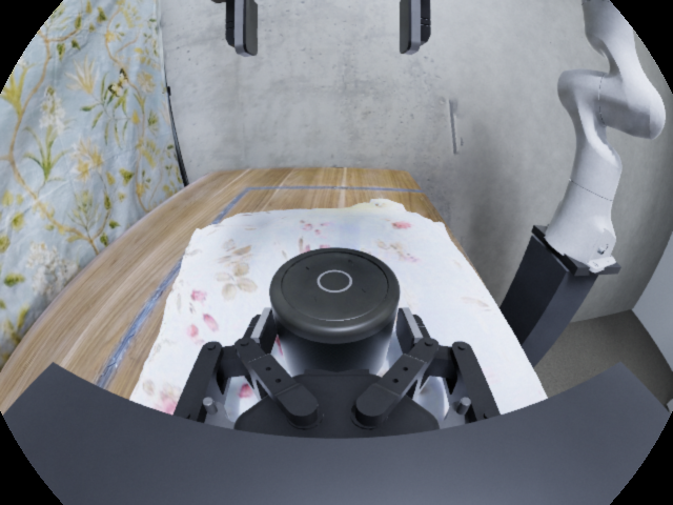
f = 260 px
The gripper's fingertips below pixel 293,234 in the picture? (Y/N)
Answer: Y
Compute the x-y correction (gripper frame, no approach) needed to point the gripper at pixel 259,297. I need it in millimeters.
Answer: 75 millimetres to the left and 17 millimetres down
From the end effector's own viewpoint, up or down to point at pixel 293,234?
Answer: up
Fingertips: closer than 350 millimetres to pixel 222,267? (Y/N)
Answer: Y
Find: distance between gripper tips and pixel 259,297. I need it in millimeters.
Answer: approximately 95 millimetres
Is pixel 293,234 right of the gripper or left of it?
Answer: left
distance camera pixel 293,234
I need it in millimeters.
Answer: approximately 309 millimetres
